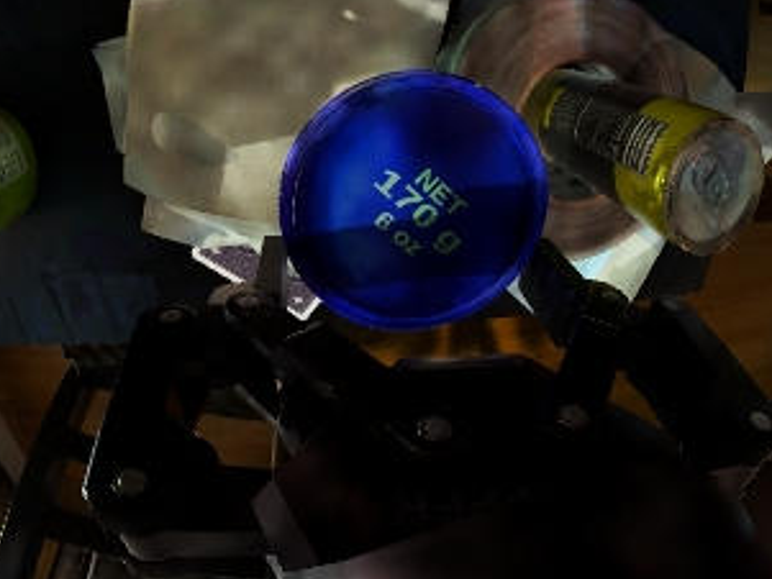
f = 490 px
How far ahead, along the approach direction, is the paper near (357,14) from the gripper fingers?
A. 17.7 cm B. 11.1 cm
B
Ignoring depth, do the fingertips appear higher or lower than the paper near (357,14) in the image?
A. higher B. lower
B
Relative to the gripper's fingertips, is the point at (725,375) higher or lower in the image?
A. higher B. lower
B
